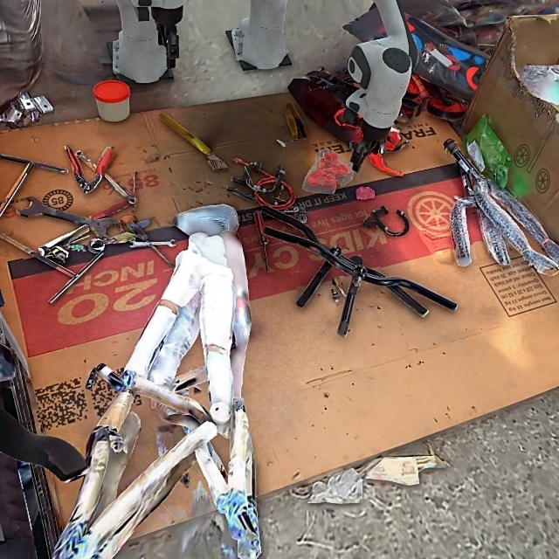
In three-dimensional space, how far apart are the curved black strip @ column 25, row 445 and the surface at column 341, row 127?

About 1.33 m, straight-line.

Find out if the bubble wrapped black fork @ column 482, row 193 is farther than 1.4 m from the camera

yes

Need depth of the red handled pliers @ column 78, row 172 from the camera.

The depth is 1.72 m.

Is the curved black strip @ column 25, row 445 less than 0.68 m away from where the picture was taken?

no

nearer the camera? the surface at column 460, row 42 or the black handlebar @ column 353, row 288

The black handlebar @ column 353, row 288 is in front.

